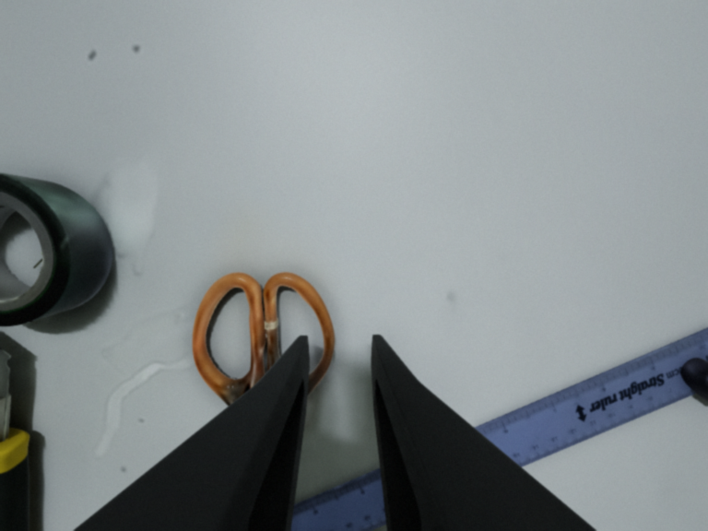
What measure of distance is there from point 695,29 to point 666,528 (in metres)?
0.245

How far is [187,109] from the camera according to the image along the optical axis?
0.121 meters

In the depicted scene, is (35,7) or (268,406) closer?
(268,406)

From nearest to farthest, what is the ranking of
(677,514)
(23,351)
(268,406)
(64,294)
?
(268,406) → (64,294) → (23,351) → (677,514)

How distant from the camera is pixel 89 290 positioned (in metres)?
0.124

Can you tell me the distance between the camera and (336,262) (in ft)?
0.435

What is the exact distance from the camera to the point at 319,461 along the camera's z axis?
5.77 inches

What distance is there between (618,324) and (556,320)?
0.031 meters

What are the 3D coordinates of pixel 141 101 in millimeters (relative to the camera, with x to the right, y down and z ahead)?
(-87, -67, 120)

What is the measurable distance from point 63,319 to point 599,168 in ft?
0.817

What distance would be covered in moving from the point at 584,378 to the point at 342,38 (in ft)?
0.627

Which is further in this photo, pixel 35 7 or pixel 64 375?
pixel 64 375

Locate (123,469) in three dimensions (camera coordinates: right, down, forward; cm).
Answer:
(-11.2, 10.0, 14.4)

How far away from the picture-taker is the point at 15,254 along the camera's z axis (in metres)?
0.127

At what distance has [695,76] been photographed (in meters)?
0.126

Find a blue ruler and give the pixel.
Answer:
(636, 383)

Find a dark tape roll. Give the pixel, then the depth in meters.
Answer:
[77,250], 0.112 meters

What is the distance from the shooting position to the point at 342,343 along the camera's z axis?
0.453ft

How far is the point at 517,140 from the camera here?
0.128 metres
